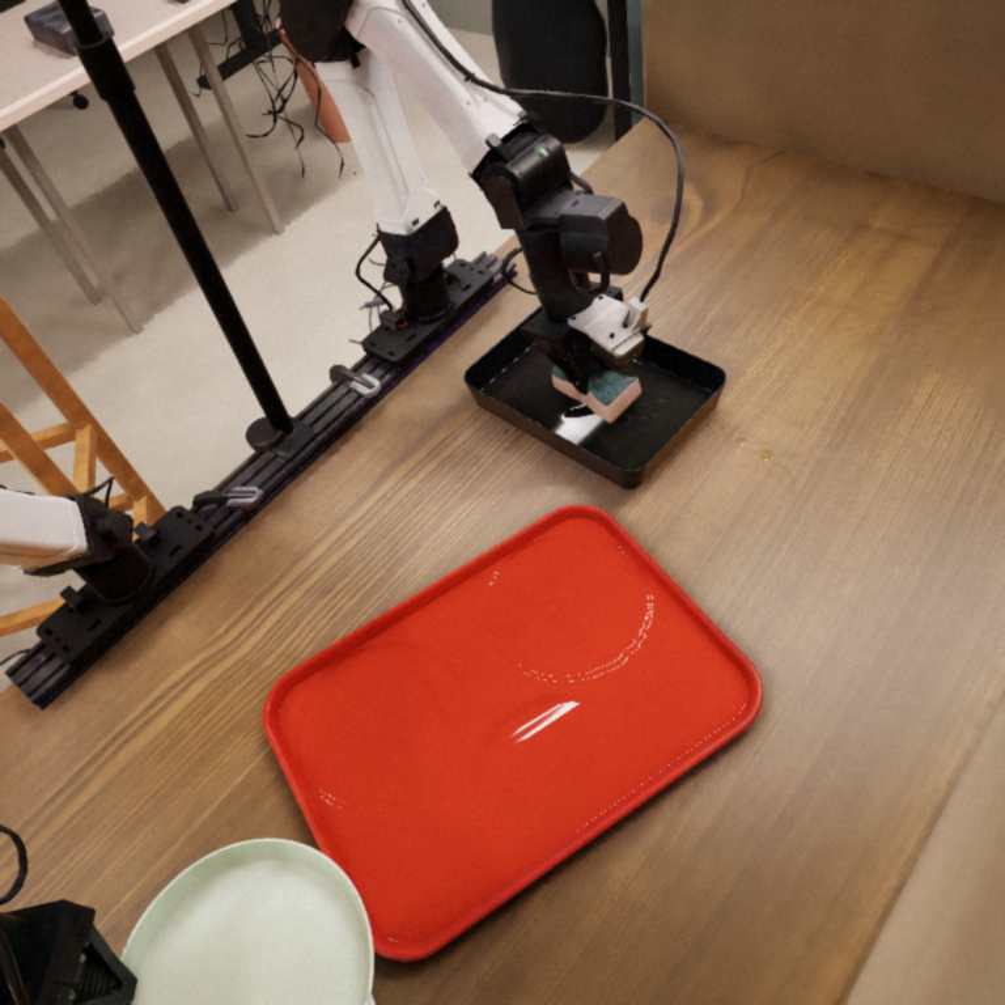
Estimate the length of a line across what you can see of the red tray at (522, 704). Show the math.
Physical span ~ 40.9 cm
Edge pixels: (316, 844), (677, 586)
Span in pixels = sqrt((677 - 316)**2 + (844 - 586)**2) = 444 px
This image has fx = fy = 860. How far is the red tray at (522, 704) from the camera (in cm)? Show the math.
Distance from the camera = focal length * physical span / span in pixels = 860 * 40.9 / 444 = 79.2 cm
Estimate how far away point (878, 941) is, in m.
0.644
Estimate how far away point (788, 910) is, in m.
0.672
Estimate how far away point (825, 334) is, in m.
1.044
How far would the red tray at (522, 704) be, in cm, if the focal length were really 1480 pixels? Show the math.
Distance from the camera = focal length * physical span / span in pixels = 1480 * 40.9 / 444 = 136.3 cm
